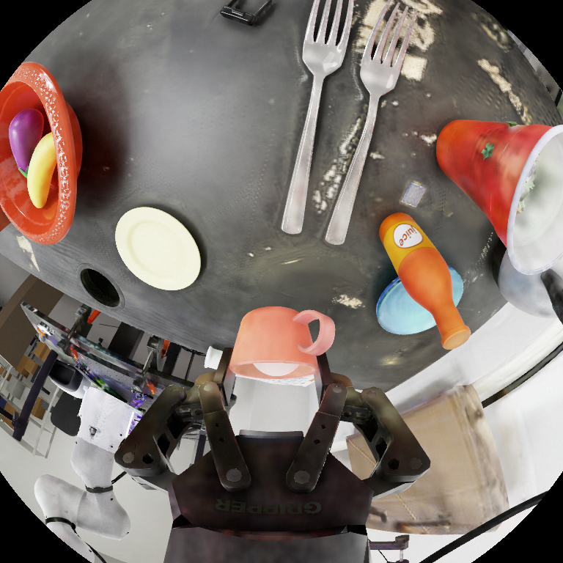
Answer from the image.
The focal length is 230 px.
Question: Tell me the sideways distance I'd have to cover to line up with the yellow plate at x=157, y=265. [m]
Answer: Should be 0.120 meters to the left.

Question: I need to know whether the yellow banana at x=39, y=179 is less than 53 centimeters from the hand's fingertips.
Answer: Yes.

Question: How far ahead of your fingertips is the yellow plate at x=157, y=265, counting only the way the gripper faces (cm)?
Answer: Approx. 7.0 centimeters.

